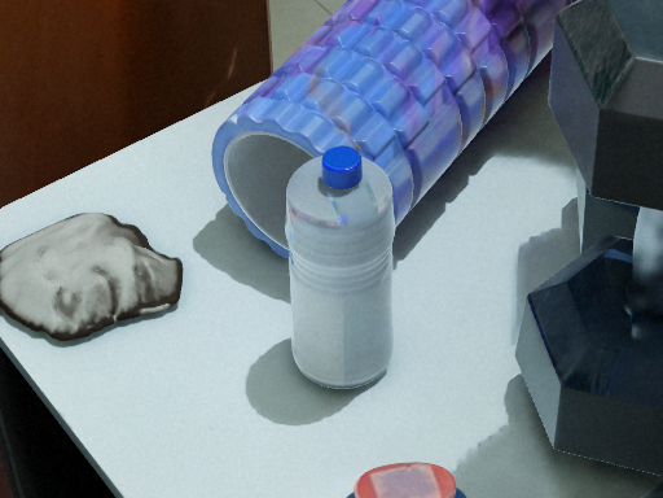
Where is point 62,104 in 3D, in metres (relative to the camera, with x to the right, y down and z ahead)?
(-0.230, -0.124, 1.512)

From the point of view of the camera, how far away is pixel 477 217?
1269 mm

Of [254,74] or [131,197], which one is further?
[254,74]

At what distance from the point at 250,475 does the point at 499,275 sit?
23.6cm

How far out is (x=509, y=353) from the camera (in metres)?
1.183

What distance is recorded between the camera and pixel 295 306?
113.2cm

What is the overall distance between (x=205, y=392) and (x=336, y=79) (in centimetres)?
22.5

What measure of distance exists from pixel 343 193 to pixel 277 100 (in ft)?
0.458

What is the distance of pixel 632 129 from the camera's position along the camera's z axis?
0.889m

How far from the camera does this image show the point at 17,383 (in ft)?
4.218

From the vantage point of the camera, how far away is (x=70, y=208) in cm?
128.7

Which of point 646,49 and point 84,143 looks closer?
point 646,49

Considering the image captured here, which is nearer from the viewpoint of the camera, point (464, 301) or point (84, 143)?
point (464, 301)

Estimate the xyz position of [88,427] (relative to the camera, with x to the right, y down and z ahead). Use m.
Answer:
(-0.158, 0.116, 1.150)

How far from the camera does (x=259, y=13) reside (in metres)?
1.597

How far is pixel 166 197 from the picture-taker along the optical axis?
1.292 metres

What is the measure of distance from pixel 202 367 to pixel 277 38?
1.482m

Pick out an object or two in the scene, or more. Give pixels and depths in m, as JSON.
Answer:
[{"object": "clear bottle", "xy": [337, 237], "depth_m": 1.064}]
